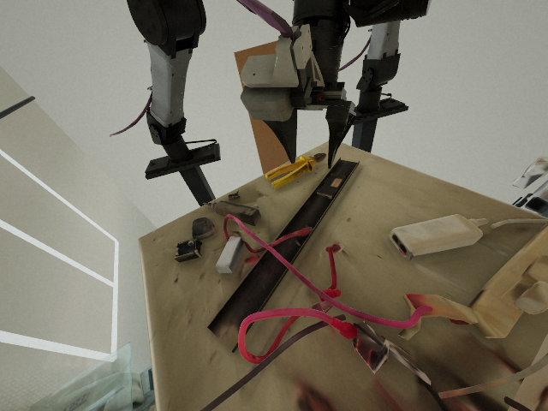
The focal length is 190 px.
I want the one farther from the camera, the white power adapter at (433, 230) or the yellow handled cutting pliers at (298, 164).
the yellow handled cutting pliers
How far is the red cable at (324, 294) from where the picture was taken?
around 21.8 centimetres
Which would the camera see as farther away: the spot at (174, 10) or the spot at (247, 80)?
the spot at (174, 10)
